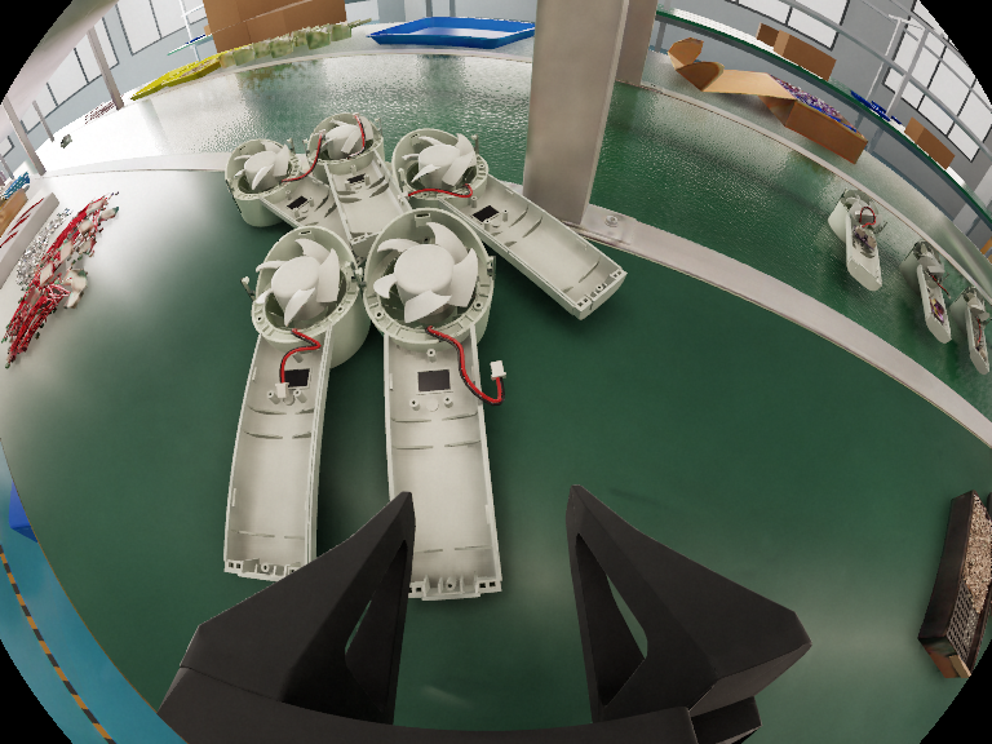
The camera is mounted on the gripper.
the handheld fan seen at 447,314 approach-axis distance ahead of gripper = 11 cm
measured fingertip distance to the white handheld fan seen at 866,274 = 37 cm
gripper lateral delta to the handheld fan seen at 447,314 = 2 cm to the left
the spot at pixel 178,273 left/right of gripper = Left
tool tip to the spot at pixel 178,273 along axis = 18 cm
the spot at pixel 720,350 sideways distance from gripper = 14 cm to the right
